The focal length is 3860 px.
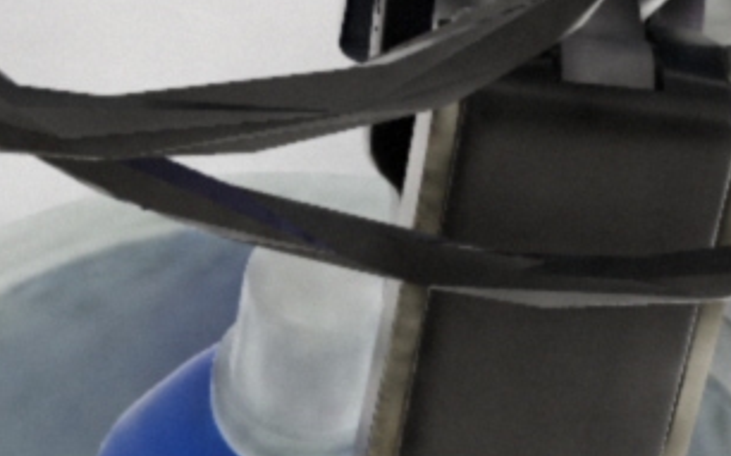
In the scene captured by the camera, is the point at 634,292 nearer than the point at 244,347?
Yes

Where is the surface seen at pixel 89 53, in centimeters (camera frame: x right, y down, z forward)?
(-4.3, -2.7, 59.8)

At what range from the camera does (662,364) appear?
0.39m

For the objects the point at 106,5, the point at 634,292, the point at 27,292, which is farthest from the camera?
the point at 106,5

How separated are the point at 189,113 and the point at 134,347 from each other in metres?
0.27

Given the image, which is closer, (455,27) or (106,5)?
(455,27)

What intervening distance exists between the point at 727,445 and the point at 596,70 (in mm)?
187

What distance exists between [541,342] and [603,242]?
14mm

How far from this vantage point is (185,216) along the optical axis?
0.35 metres

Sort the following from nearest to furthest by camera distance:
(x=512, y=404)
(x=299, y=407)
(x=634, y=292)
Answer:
(x=634, y=292) < (x=512, y=404) < (x=299, y=407)

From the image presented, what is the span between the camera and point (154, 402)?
1.621 ft

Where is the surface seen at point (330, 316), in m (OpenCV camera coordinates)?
(-0.004, 0.011, 0.466)

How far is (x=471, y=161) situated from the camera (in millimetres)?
376

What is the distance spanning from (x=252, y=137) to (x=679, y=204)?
83 mm

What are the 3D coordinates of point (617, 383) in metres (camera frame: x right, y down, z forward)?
(0.026, 0.016, 0.394)

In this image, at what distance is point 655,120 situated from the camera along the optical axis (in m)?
0.38

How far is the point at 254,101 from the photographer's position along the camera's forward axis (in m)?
0.31

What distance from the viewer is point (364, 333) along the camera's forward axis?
468mm

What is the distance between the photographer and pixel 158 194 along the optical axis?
34.5 cm

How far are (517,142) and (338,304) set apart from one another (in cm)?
9.6

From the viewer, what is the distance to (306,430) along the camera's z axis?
0.48 m

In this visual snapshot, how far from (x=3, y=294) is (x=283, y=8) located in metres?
0.08
